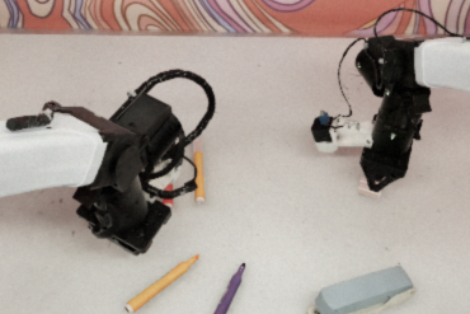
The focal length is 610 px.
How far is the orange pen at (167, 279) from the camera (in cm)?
83.4
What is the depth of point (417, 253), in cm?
91.5
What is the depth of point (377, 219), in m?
0.953
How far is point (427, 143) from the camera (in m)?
1.082
